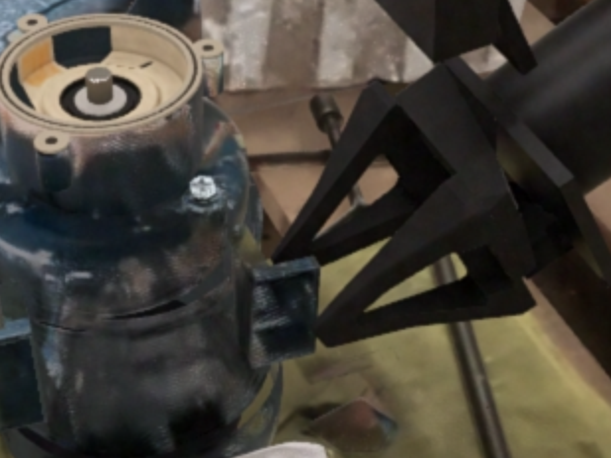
the blue water pump located at (x=72, y=376) depth from viewpoint (cm) ... 45.7
d(the blue water pump located at (x=72, y=376), the spot at (x=222, y=293)) (cm) ... 6.6
dist the spot at (x=155, y=194) to the spot at (x=475, y=251) (cm) ... 11.7
depth of the spot at (x=155, y=194) (cm) ... 44.0
estimated depth of the spot at (x=222, y=293) (cm) ... 46.4
measured depth of the spot at (x=341, y=121) (cm) ... 71.2
closer: the spot at (x=408, y=429) or the spot at (x=151, y=429) ... spot at (x=151, y=429)
